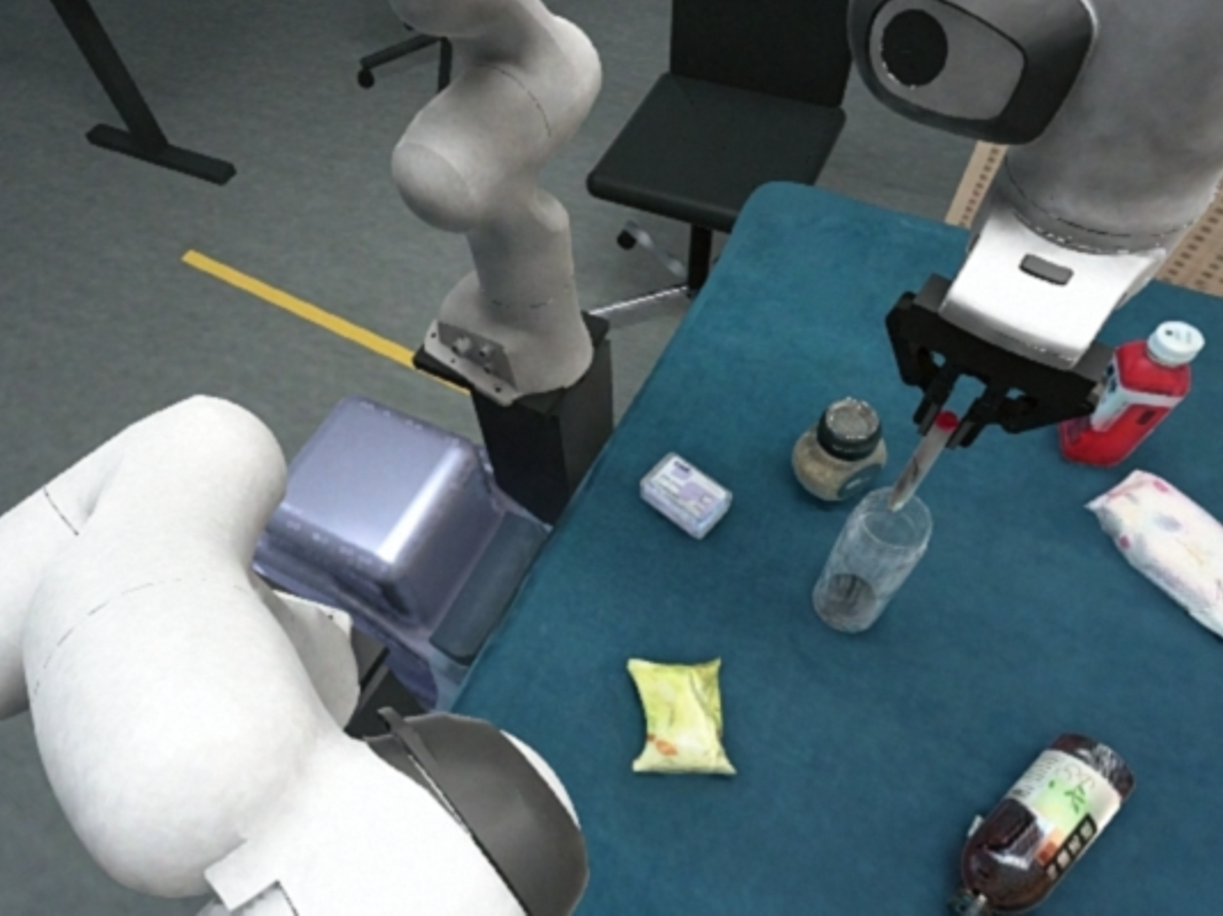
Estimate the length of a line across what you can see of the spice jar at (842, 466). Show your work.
True size ≈ 9.1 cm
Endpoints: (792, 454), (876, 475)
Apparent size = √((876 − 792)² + (475 − 454)²) = 87 px
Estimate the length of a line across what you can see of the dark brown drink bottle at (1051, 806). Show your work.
True size ≈ 17.3 cm
Endpoints: (975, 901), (1103, 744)
Apparent size = √((1103 − 975)² + (901 − 744)²) = 203 px
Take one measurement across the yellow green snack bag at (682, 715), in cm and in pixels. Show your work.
True size ≈ 9.8 cm
Endpoints: (680, 666), (685, 773)
Apparent size = √((685 − 680)² + (773 − 666)²) = 107 px
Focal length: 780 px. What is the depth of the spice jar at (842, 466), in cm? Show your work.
Depth = focal length × true size / apparent size = 780 × 9.1 / 87 = 81.6 cm
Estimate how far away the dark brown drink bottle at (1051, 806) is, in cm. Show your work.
Depth = focal length × true size / apparent size = 780 × 17.3 / 203 = 66.5 cm
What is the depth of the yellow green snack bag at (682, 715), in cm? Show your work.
Depth = focal length × true size / apparent size = 780 × 9.8 / 107 = 71.4 cm
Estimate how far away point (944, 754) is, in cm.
72.8
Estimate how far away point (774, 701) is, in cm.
76.7
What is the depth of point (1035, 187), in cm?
35.7
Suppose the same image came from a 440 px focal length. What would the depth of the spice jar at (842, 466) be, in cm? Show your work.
Depth = focal length × true size / apparent size = 440 × 9.1 / 87 = 46.0 cm
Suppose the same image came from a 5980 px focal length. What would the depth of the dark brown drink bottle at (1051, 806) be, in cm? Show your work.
Depth = focal length × true size / apparent size = 5980 × 17.3 / 203 = 509.6 cm
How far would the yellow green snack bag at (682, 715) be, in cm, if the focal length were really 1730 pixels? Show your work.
Depth = focal length × true size / apparent size = 1730 × 9.8 / 107 = 158.4 cm
